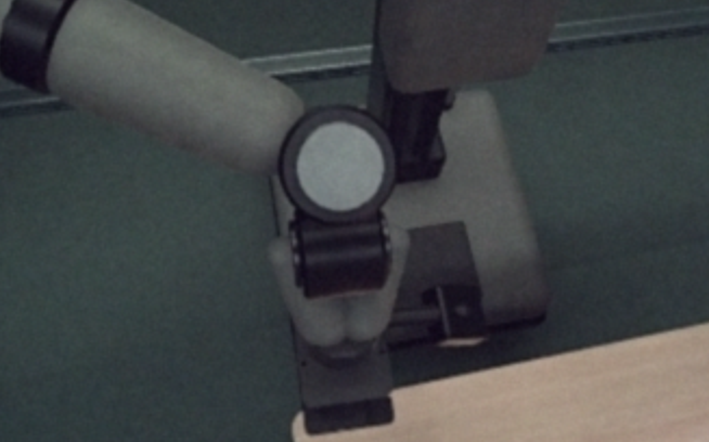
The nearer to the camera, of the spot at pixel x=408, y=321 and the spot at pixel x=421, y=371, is the spot at pixel x=408, y=321.
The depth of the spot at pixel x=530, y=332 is 1.36 metres.
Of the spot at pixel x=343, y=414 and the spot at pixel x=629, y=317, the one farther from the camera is the spot at pixel x=629, y=317.
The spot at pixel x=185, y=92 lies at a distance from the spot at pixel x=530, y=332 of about 1.16 metres.
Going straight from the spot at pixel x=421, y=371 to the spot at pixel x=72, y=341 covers 0.70 metres.
